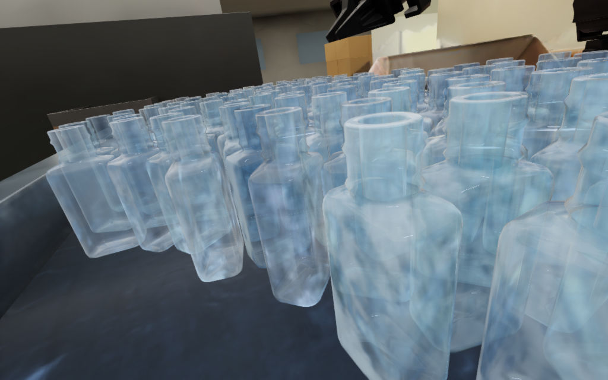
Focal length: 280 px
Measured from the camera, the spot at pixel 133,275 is 0.161 metres away.
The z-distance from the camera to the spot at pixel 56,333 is 0.128 metres.
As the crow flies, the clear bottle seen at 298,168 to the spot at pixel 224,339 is 0.075 metres.
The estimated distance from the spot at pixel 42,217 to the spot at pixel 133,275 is 0.100 metres.
